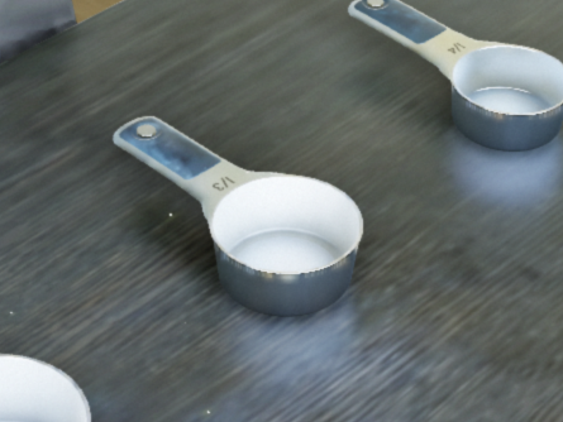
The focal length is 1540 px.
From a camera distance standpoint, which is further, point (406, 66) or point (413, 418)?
point (406, 66)

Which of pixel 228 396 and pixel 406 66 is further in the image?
pixel 406 66

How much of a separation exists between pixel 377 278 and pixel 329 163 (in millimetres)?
83

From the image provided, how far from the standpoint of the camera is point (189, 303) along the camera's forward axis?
65.2 centimetres

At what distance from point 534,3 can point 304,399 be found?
1.069 ft

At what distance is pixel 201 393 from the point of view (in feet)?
2.008

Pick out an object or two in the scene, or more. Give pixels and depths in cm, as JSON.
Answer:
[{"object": "small metal measuring cup", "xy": [496, 87], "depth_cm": 77.5}]

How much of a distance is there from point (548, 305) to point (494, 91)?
15.6cm

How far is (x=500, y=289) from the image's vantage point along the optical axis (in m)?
0.662

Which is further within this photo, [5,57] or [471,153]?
[5,57]

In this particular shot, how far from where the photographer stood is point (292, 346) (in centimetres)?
63.3

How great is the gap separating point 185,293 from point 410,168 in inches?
5.31

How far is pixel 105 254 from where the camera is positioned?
0.675 meters

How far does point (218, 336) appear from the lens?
637mm

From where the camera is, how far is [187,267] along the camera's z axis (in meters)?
0.670

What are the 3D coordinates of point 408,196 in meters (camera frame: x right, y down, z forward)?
(0.058, -0.007, 0.710)

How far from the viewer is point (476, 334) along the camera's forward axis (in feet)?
2.102

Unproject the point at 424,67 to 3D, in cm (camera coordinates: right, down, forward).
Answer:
(7.3, -7.4, 79.2)
